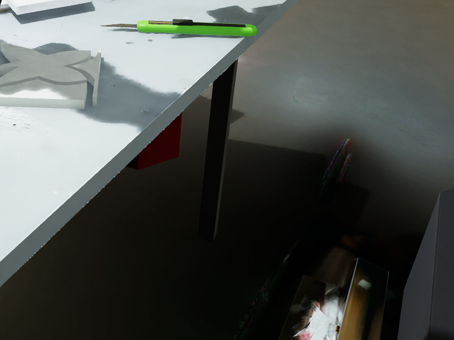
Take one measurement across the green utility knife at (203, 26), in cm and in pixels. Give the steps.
Actual span ≈ 14.3 cm
Edges: (124, 23), (256, 29)
Span in pixels = sqrt((256 - 124)^2 + (29 - 23)^2) = 132 px
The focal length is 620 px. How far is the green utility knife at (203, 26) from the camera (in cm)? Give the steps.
Depth = focal length * actual span / span in pixels = 620 * 14.3 / 132 = 67.2 cm
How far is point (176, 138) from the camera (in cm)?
132.8
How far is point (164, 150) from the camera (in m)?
1.327
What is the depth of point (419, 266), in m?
0.918
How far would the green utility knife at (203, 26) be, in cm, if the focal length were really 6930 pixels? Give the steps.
Depth = focal length * actual span / span in pixels = 6930 * 14.3 / 132 = 750.8 cm
